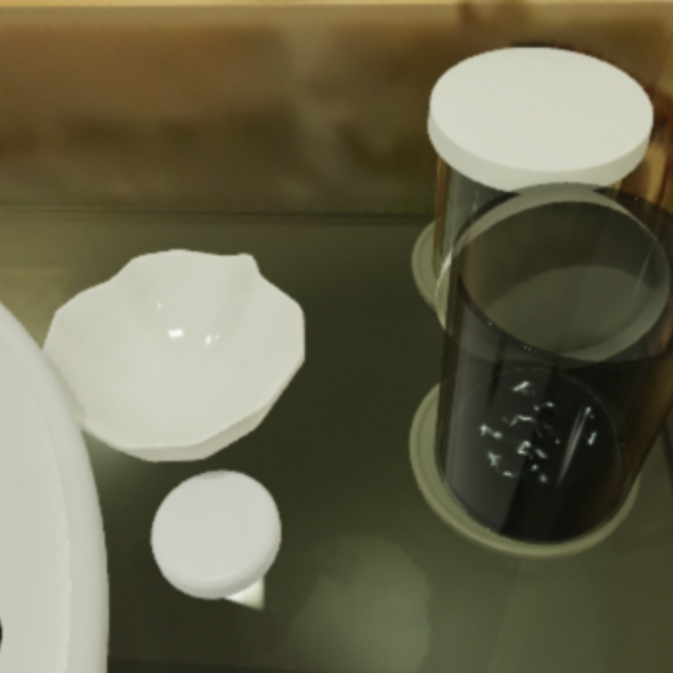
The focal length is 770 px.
Can I get the width of the dark glass tumbler located at (x=576, y=264)? Write numbers in words.
seven centimetres
Figure out the length of the dark glass tumbler located at (x=576, y=264). Write numbers in words.
twelve centimetres
Give an estimate of the distance between the white scalloped dish located at (x=218, y=323) and the dark glass tumbler located at (x=576, y=264). Write numbers in words.
fifteen centimetres
Please tell me whether the dark glass tumbler located at (x=576, y=264) or the white scalloped dish is farther from the camera.
the white scalloped dish
